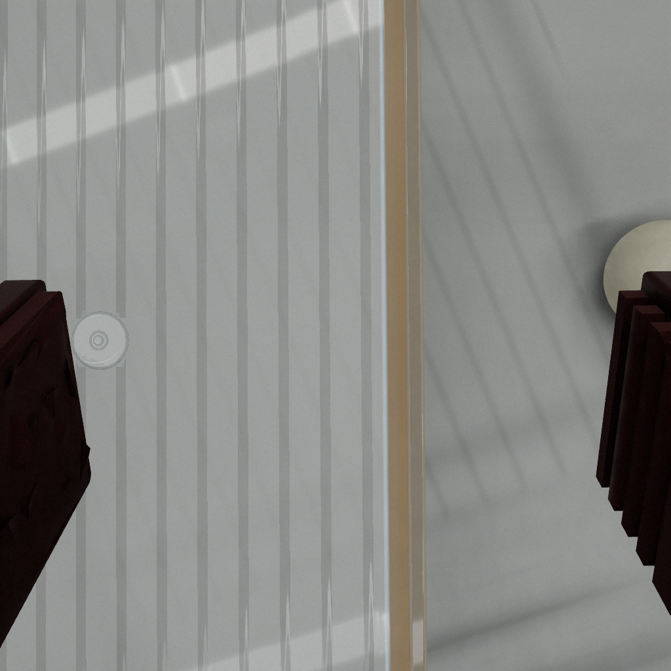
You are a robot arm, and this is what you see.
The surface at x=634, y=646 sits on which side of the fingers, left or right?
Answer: Right.
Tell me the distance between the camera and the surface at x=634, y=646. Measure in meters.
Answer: 0.190 m.
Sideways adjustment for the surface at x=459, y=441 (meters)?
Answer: 0.028 m right.
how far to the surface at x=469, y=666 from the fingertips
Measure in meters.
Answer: 0.140 m.
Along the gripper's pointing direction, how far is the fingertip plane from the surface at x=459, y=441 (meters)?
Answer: 0.099 m.
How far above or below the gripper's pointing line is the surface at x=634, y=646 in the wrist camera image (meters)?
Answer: 0.107 m down.
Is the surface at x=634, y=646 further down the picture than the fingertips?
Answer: Yes.
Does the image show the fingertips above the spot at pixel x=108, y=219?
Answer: No.
